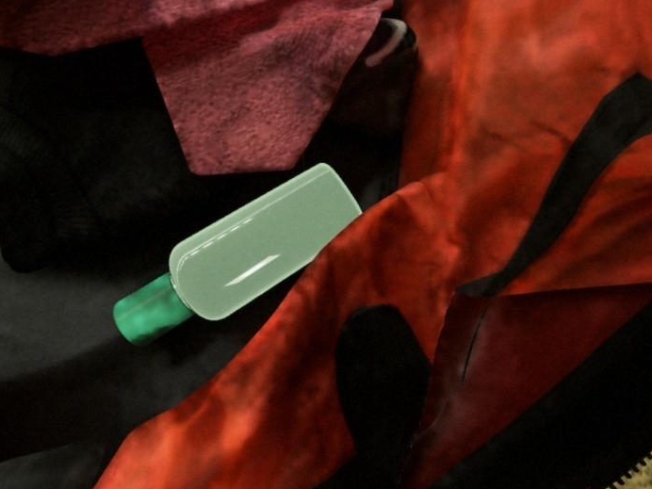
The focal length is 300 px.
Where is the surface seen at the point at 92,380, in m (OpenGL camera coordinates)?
(-0.106, -0.061, -0.136)

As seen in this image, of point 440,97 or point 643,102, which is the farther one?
point 440,97

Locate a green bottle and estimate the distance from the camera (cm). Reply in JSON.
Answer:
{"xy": [203, 283], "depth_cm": 12.6}

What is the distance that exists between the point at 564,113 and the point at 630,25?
3.2 cm

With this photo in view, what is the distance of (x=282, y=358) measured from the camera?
3.02 inches

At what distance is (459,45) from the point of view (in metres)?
0.14

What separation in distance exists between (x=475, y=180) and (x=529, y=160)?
0.061 ft

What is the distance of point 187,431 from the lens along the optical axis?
65 millimetres

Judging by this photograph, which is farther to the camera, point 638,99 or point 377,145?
point 377,145

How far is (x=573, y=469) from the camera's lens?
0.199ft

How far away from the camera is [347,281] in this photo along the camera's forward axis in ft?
0.35

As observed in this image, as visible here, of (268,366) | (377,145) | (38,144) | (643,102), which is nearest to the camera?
(268,366)

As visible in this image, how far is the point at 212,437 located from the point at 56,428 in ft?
0.40

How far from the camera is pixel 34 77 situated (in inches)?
5.01

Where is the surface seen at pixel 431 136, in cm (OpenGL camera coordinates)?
(4.8, 5.0, -14.0)

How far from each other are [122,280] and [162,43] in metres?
0.11

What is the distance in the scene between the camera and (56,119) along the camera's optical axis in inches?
4.94

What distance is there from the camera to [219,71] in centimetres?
12.4
